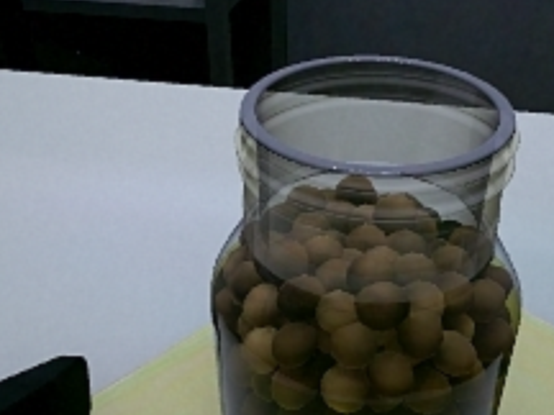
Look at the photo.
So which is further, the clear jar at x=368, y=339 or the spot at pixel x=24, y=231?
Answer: spot at pixel x=24, y=231
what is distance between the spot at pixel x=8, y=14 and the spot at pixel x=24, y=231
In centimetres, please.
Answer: 54.2
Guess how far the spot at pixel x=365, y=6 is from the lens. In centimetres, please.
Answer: 143.4
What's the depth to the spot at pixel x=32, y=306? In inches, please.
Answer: 7.5
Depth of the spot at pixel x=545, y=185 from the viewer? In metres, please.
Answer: 0.239
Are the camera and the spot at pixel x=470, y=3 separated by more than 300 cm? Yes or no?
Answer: No
